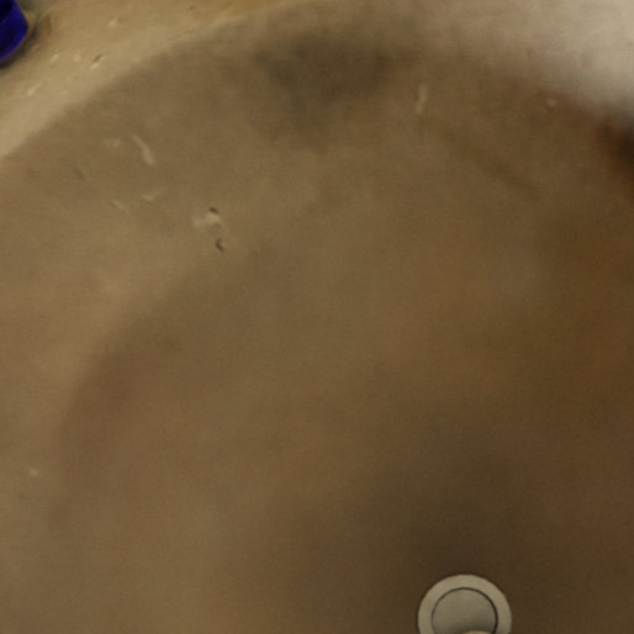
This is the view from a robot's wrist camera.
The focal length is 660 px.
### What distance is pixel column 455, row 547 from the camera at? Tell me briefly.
Pixel column 455, row 547 is at a depth of 33.8cm.

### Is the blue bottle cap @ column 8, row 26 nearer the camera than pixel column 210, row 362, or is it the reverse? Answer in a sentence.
Between the blue bottle cap @ column 8, row 26 and pixel column 210, row 362, the lens is nearest to the blue bottle cap @ column 8, row 26.

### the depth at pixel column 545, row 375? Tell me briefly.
From the lens, pixel column 545, row 375 is about 33.1cm away.

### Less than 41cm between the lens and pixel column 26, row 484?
yes

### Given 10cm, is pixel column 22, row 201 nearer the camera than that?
no

